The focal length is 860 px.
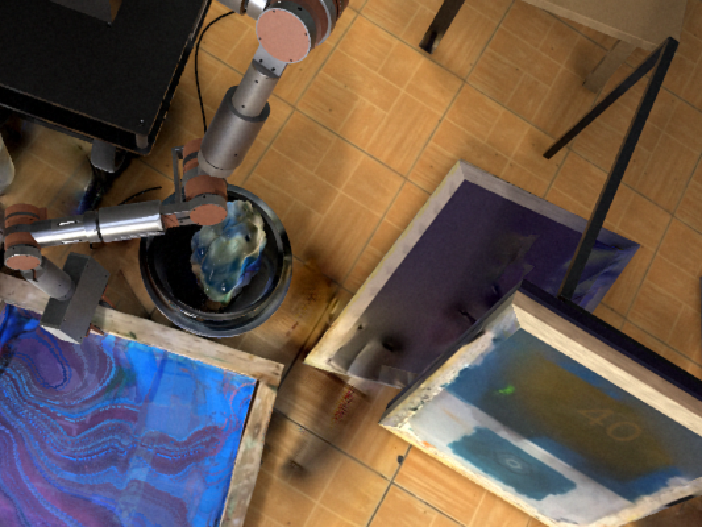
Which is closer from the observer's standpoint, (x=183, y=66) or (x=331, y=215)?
(x=183, y=66)

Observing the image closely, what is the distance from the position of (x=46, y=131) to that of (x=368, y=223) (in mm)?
730

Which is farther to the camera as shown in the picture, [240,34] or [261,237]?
[240,34]

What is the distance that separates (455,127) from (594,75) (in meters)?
0.381

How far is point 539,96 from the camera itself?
215.4cm

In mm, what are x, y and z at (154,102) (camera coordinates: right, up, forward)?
(-347, 285, 1531)

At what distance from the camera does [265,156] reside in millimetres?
1964

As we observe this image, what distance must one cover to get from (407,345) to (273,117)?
23.95 inches

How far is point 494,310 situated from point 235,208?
51.8cm

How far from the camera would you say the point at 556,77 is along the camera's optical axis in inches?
85.82

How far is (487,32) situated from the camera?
7.127ft

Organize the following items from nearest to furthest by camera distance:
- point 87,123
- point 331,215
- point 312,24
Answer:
point 312,24 < point 87,123 < point 331,215

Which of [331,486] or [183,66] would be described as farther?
[331,486]

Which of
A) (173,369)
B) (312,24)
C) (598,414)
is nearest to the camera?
(312,24)

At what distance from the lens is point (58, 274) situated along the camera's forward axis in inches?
58.05

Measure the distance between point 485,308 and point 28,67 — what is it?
1.053m

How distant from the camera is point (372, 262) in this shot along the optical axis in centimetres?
194.9

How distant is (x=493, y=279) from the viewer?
1.946 meters

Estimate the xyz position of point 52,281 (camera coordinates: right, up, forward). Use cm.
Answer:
(-50.4, -3.0, 146.3)

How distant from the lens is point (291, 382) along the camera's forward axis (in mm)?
1842

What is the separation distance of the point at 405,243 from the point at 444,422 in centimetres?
42.1

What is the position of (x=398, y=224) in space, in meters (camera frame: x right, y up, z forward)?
(0.109, 0.089, 1.987)

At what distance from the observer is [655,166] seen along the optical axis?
217.1 cm
